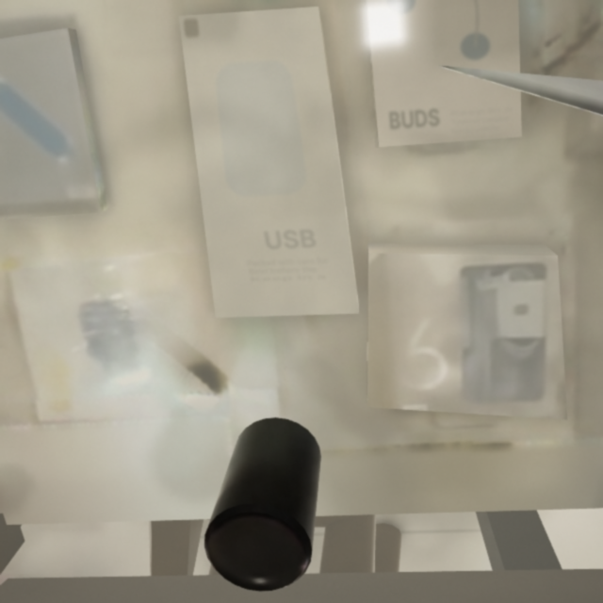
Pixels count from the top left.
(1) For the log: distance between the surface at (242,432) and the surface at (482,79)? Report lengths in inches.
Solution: 3.6 in
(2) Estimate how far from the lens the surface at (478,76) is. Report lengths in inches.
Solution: 4.0 in
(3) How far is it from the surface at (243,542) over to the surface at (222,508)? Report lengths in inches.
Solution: 0.3 in
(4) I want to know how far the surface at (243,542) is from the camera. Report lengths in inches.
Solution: 4.3 in
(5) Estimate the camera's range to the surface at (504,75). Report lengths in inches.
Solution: 4.0 in
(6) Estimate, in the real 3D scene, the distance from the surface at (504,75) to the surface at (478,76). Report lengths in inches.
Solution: 0.2 in
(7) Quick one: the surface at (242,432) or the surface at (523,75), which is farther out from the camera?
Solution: the surface at (242,432)
